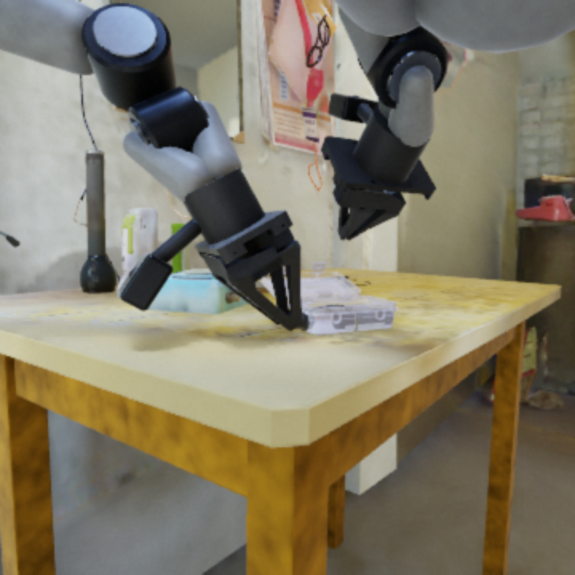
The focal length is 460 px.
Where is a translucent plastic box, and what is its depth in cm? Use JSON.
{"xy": [336, 313], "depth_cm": 44.1}
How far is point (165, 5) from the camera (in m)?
0.96
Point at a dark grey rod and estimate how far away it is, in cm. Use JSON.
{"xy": [95, 281], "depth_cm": 67.1}
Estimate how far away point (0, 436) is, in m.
0.57
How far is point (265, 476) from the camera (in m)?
0.33
